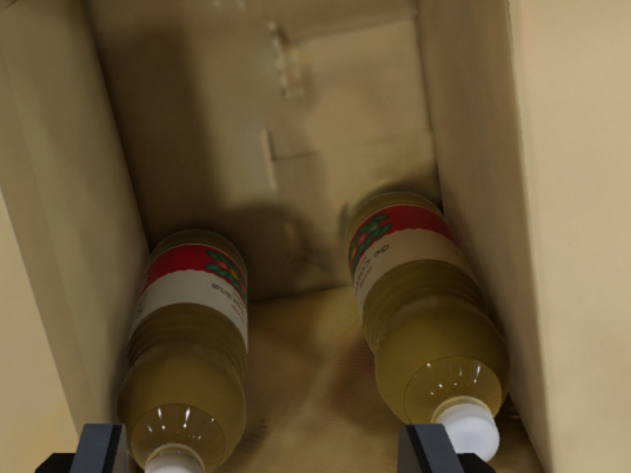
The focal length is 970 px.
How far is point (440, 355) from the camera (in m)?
0.52
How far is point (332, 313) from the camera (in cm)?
71.9
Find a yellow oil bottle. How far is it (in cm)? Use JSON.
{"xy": [412, 339], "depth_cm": 53.1}
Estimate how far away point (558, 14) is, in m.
0.40
